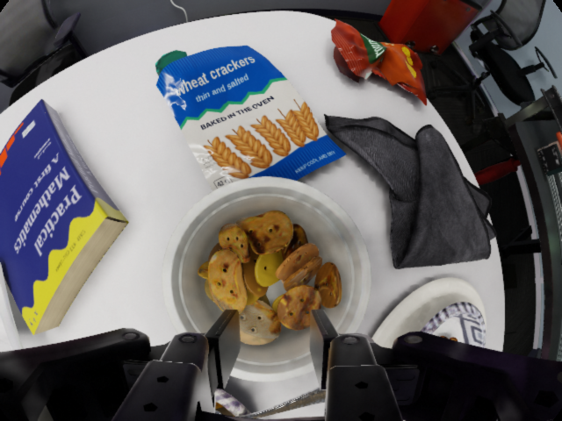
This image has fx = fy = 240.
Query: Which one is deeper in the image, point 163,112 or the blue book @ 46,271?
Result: point 163,112
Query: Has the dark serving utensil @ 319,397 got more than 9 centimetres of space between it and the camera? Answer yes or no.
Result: yes
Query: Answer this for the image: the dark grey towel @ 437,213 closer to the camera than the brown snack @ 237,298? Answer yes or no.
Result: no
